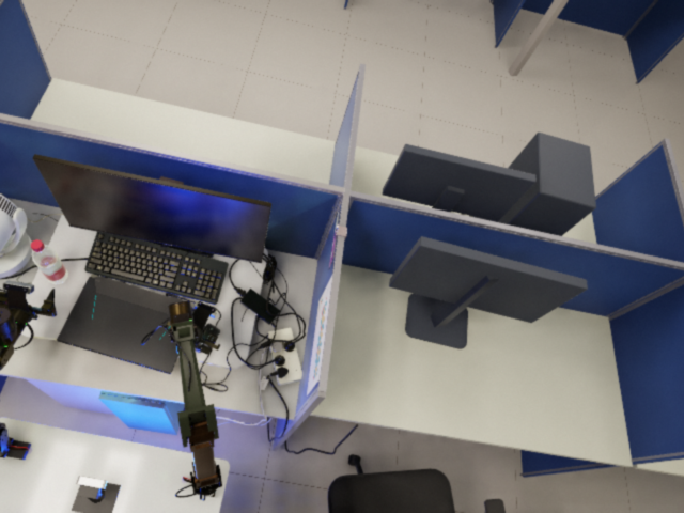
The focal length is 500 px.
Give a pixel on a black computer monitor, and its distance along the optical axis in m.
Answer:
[165,215], 1.420 m

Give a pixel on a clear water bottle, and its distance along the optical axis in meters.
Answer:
[47, 265], 1.460 meters

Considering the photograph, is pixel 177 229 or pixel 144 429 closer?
pixel 177 229

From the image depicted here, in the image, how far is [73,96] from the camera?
1.99 m

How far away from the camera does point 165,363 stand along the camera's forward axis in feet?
5.01

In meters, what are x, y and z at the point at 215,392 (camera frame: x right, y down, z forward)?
(-0.410, 0.441, 1.598)

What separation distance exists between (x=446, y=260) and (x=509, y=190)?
0.34 meters

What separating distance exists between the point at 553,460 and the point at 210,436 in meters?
1.70

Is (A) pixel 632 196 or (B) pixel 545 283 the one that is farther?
(A) pixel 632 196

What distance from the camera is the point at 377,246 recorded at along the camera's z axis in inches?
69.67

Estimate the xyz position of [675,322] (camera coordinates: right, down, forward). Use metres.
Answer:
(1.141, 0.225, 1.746)

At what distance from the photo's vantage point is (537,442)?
5.784 feet

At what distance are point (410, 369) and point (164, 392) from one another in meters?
0.84

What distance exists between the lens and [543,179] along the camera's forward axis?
1.65m

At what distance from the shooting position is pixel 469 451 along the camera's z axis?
2.46 m

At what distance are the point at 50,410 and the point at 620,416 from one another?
2.31m

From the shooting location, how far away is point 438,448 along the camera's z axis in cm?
243.1

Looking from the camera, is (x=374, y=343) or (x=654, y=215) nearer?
(x=374, y=343)

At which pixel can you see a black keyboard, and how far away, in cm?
[111,257], 163.0 cm

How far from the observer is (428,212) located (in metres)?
1.55
